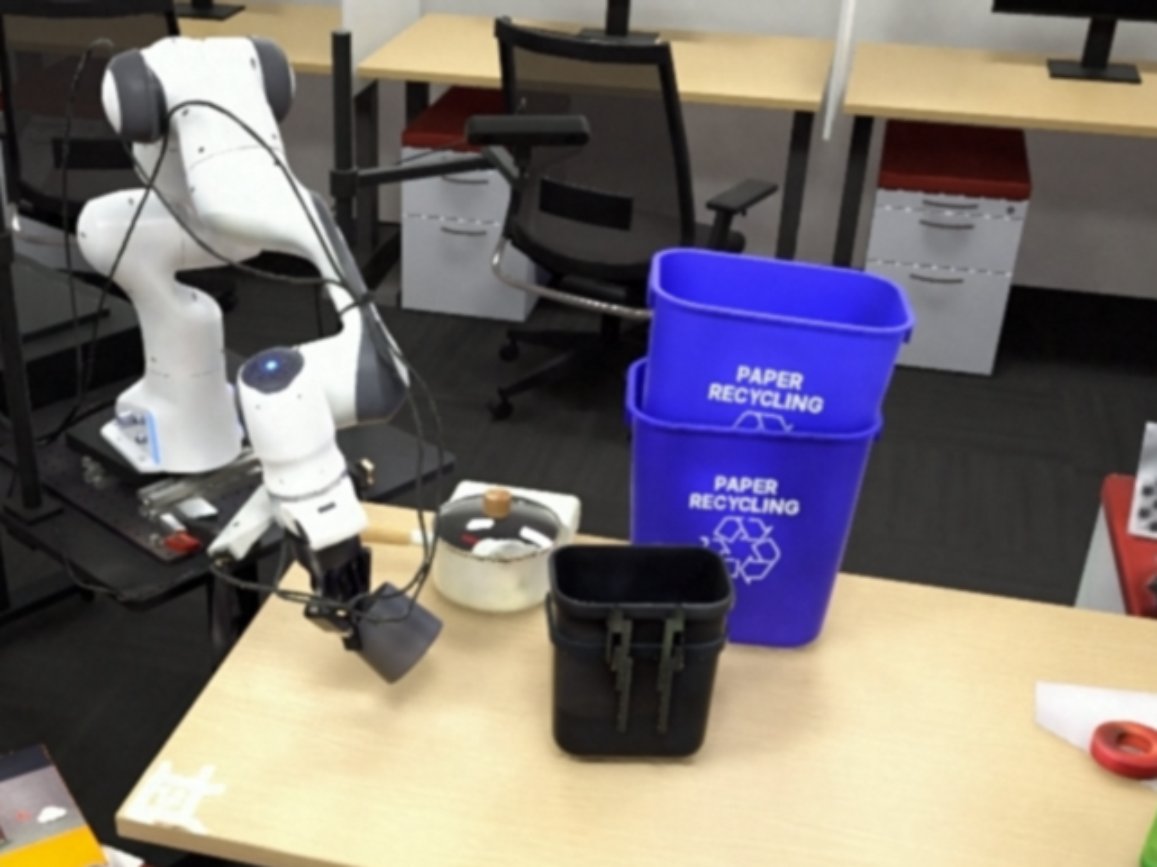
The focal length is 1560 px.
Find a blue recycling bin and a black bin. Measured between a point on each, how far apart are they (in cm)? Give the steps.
Blue recycling bin: pixel (774, 330), depth ≈ 169.6 cm
Black bin: pixel (698, 581), depth ≈ 172.0 cm
Offset across the image ≈ 28.3 cm
Depth offset = 172.0 - 169.6 = 2.4 cm
Distance = sqrt(offset across the image^2 + depth offset^2) = sqrt(28.3^2 + 2.4^2) = 28.4 cm
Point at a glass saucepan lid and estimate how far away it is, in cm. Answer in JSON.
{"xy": [489, 521], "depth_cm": 198.3}
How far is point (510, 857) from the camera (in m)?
1.596
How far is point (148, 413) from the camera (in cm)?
219.3
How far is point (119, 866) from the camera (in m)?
1.843
